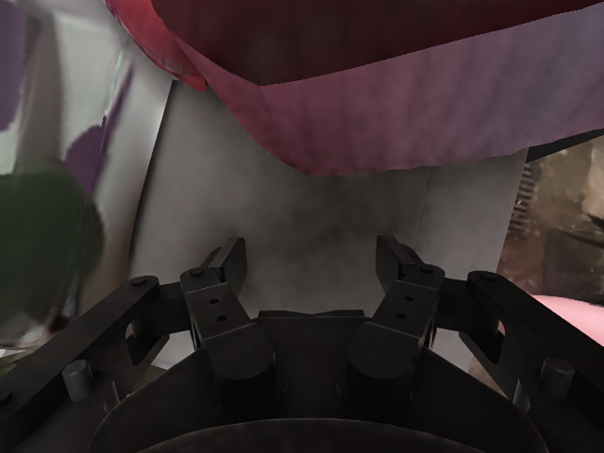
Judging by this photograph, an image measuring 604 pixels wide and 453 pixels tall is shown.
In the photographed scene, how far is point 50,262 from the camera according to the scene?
0.582 ft

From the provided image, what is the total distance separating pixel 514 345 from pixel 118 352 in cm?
11.0

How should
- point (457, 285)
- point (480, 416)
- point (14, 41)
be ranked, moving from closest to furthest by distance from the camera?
point (480, 416)
point (457, 285)
point (14, 41)

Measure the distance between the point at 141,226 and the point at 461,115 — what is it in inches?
7.80

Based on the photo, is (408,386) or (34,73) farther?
(34,73)

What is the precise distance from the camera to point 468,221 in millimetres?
199

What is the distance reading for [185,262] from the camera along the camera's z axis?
0.20 m

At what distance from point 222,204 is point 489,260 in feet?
0.60

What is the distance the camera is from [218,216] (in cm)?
19.6

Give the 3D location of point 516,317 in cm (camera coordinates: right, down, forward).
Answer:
(5.8, 2.4, 8.0)

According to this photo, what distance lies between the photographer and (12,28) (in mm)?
164

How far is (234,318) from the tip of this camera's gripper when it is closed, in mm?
83

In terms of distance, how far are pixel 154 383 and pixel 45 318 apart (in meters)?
0.17

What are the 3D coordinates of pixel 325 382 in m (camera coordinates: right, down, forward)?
(0.005, 0.033, 0.063)

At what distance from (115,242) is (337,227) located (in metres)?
0.14

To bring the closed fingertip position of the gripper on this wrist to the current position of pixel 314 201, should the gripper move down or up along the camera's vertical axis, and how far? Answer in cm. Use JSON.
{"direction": "up", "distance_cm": 3.0}

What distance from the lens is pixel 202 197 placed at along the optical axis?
0.647ft

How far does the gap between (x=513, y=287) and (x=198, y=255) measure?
0.17m

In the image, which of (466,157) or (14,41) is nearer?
(466,157)

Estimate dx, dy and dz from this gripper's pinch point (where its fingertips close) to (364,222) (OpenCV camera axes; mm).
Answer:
(36, -17, 39)

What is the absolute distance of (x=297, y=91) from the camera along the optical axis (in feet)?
0.16

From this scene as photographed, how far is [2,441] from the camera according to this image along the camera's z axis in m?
0.06

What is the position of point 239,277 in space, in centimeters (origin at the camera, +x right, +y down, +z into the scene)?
(-2.9, 2.4, 14.0)

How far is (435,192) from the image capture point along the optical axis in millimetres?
198

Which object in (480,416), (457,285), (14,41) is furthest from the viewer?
(14,41)

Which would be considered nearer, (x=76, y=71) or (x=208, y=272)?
(x=208, y=272)

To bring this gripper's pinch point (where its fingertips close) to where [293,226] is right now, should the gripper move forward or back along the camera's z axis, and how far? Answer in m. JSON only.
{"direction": "forward", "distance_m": 0.040}
